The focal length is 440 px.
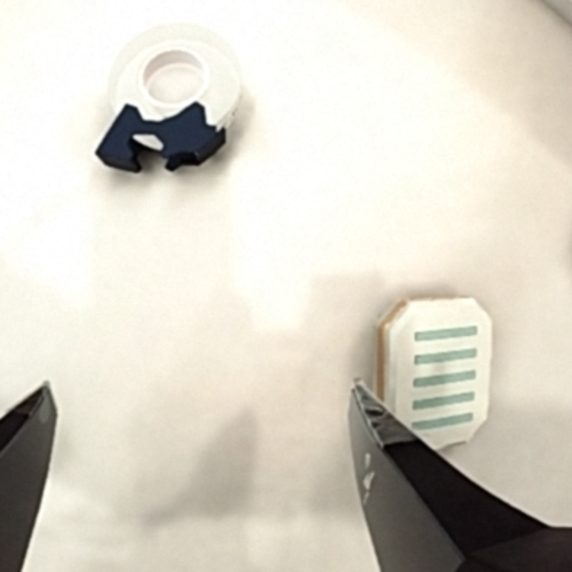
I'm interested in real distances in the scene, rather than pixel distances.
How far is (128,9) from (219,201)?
9.3 cm

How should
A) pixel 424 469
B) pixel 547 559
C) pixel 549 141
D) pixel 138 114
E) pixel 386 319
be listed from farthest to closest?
1. pixel 549 141
2. pixel 386 319
3. pixel 138 114
4. pixel 424 469
5. pixel 547 559

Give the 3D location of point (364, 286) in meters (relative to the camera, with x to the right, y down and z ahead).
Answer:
(0.029, 0.000, 0.162)

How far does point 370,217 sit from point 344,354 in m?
0.052

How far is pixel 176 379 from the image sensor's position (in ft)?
0.503

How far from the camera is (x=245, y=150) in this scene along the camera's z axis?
15.5 centimetres

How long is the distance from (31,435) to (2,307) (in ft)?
0.262

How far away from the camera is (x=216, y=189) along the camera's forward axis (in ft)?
0.505

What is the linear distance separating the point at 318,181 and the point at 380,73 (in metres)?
0.055

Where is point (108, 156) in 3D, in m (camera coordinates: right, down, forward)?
(-0.059, -0.042, 0.131)

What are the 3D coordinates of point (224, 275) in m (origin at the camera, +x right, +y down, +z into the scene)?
(-0.022, -0.004, 0.155)

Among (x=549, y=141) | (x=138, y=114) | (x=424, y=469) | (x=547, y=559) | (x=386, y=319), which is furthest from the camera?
(x=549, y=141)

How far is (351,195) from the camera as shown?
0.161m

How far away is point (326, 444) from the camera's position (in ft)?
0.530

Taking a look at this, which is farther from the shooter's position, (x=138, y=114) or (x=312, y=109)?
(x=312, y=109)

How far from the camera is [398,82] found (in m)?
0.163

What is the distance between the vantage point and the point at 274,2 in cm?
15.6

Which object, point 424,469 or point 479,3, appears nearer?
point 424,469

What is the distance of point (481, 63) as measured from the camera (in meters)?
0.169

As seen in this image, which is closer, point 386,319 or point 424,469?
point 424,469

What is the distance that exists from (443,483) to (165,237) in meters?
0.120

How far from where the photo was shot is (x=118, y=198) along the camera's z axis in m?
0.149

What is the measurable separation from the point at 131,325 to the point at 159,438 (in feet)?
0.146
